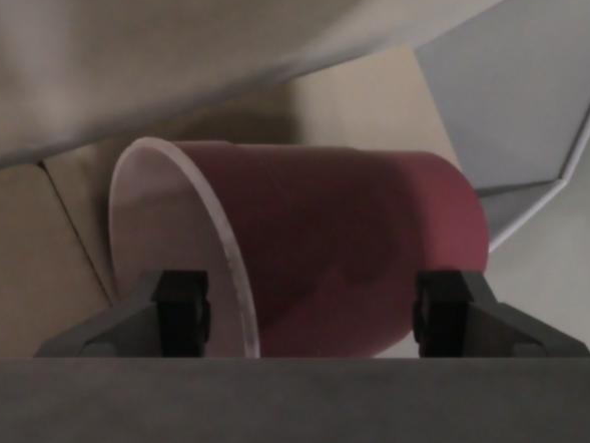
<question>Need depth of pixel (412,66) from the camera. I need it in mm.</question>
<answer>266</answer>
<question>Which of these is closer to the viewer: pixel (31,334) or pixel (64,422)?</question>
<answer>pixel (64,422)</answer>
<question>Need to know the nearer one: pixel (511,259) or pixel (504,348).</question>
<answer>pixel (504,348)</answer>
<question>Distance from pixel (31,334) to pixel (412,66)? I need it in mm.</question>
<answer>179</answer>
